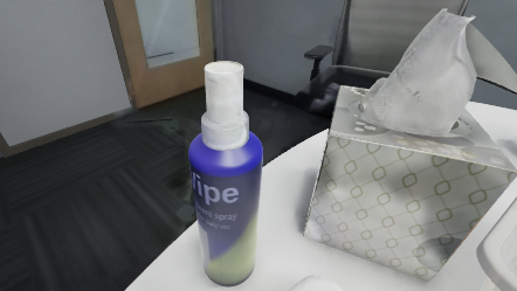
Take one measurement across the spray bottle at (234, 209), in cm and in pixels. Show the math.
Actual size: about 4.6 cm
Edges: (195, 209), (259, 209)
Apparent size = 259 - 195 = 64 px
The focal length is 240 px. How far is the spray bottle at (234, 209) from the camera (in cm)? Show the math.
Depth = focal length * actual size / apparent size = 240 * 4.6 / 64 = 17.2 cm
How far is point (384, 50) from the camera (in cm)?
118.9
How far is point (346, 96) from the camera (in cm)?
24.5
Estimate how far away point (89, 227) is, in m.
1.087
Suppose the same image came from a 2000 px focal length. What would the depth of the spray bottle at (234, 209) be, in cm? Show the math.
Depth = focal length * actual size / apparent size = 2000 * 4.6 / 64 = 143.8 cm
